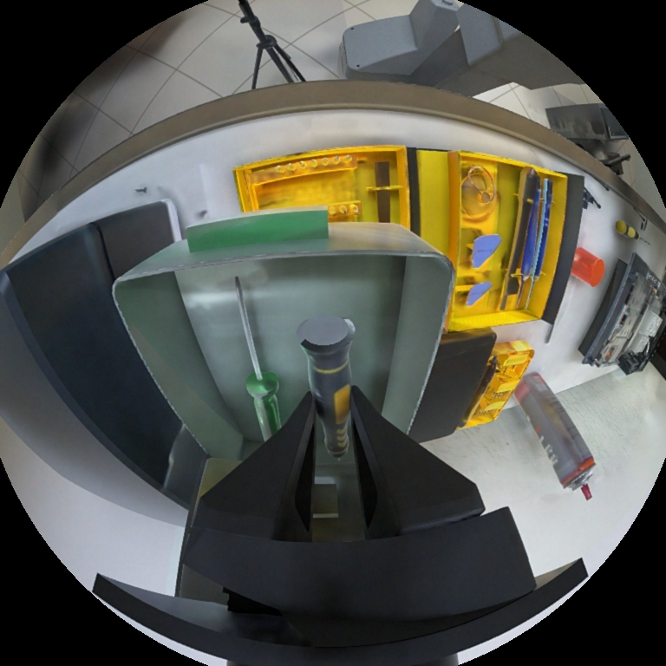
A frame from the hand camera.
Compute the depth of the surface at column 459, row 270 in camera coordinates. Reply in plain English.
About 0.182 m.
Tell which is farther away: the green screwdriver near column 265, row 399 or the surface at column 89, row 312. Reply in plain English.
The green screwdriver near column 265, row 399, it's more distant.
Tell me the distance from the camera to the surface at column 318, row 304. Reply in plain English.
That's 0.132 m.
